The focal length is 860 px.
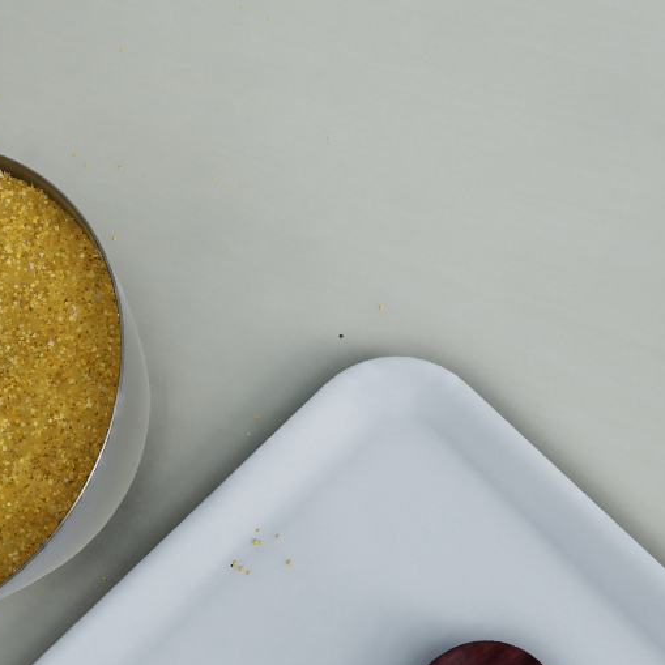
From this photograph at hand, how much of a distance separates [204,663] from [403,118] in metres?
0.208

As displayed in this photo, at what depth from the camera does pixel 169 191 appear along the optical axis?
0.336m

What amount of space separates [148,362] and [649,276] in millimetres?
178

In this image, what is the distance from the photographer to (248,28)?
13.94 inches

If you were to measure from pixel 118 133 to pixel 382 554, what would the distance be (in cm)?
19.6

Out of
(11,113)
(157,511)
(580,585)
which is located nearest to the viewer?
(580,585)

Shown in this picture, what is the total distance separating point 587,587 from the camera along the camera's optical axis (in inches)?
10.44

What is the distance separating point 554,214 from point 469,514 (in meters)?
0.110

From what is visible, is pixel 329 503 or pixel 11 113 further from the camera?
pixel 11 113

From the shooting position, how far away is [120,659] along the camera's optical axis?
27.8 cm

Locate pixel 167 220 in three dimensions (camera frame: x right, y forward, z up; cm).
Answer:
(-6.3, 33.3, 4.3)

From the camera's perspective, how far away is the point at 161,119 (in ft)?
1.139

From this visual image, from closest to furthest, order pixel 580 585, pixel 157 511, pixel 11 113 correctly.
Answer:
pixel 580 585, pixel 157 511, pixel 11 113

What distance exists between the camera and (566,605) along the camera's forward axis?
0.265m

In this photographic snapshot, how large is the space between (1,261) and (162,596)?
12.0 cm

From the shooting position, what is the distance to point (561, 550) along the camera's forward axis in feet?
0.882

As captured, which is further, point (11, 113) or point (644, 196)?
point (11, 113)

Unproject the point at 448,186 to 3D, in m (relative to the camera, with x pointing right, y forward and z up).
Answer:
(0.042, 0.319, 0.053)

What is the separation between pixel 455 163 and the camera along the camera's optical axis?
0.322 metres

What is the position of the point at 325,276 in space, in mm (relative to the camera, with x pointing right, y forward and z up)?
(-2, 316, 20)

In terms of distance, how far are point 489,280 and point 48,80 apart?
201 mm

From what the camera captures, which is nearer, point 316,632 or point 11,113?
point 316,632

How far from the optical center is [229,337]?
31.4cm
